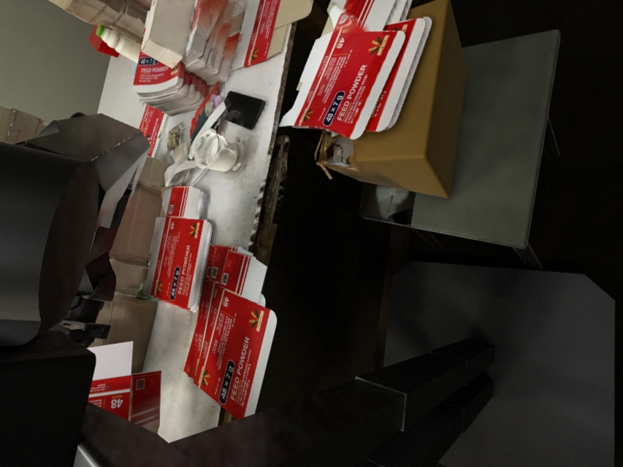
the spot at (x=155, y=47) z-depth - 81.3 cm
the spot at (x=57, y=301) z-depth - 22.6 cm
the flattened red box at (x=249, y=327) z-depth - 65.6 cm
the red box blank at (x=174, y=249) z-depth - 87.7 cm
the red box blanks at (x=347, y=66) z-depth - 65.1 cm
